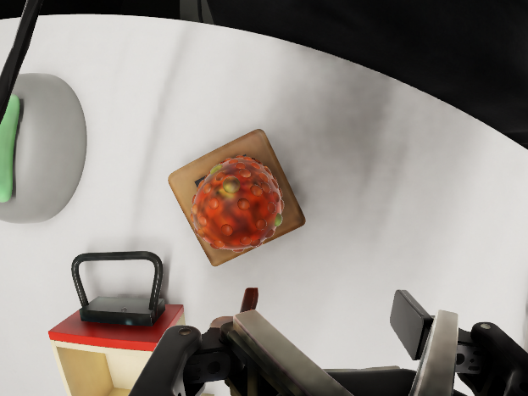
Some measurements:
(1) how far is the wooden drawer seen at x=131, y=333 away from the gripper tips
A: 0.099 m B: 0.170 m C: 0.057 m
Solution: B
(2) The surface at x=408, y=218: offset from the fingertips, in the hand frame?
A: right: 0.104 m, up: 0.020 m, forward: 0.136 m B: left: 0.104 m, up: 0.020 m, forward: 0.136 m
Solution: A
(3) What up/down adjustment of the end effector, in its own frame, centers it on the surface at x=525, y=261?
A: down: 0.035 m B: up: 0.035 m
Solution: A
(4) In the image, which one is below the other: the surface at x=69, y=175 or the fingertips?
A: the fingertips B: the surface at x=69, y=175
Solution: A
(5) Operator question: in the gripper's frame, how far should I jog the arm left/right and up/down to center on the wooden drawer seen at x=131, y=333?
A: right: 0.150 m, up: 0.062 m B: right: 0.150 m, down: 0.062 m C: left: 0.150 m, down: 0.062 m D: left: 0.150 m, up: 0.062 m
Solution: C
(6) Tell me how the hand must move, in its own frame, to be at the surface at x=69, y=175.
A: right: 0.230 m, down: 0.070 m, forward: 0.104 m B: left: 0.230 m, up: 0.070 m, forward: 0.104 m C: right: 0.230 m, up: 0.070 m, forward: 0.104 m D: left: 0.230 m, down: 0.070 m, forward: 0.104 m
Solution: B
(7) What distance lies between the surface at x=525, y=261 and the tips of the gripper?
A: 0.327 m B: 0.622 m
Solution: A
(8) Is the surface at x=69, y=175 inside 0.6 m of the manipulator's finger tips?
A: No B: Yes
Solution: B
